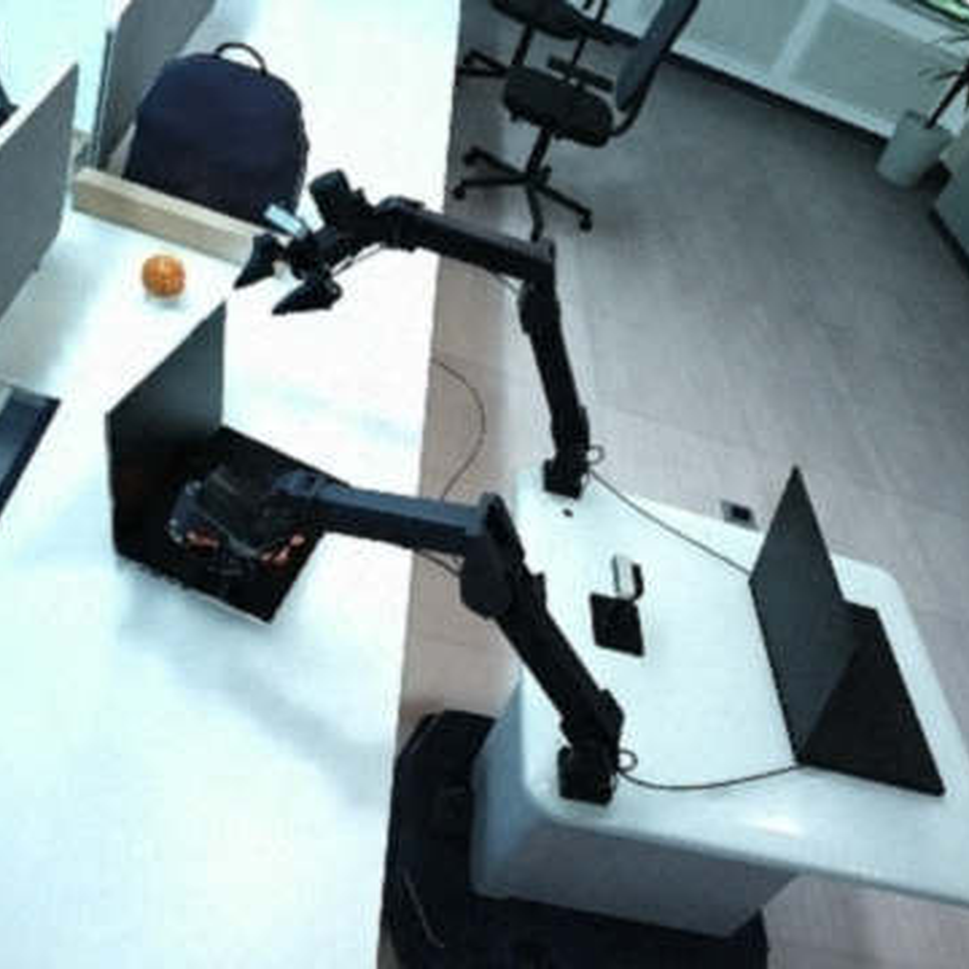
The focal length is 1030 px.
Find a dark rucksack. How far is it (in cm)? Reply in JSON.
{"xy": [230, 146], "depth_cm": 190.9}
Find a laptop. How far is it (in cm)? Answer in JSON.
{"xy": [816, 687], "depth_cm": 148.4}
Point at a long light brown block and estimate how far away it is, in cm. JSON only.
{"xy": [203, 227], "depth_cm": 192.2}
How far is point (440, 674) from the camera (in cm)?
240.6
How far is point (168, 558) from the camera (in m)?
1.38
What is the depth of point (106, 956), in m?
1.02
